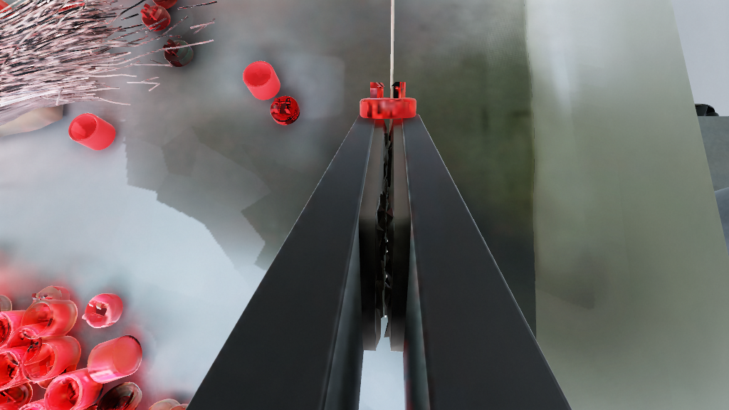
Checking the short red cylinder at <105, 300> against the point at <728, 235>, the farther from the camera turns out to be the point at <728, 235>.
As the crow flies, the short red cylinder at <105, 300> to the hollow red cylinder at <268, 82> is 4.4 inches.
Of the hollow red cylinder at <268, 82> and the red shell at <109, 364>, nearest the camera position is the red shell.
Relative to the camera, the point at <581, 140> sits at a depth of 5.4 inches.
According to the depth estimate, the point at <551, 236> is 5.0 inches from the camera.
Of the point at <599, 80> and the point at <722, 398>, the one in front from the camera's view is the point at <722, 398>.
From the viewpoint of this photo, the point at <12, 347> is 4.8 inches away.
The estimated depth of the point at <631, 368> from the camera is 4.5 inches.
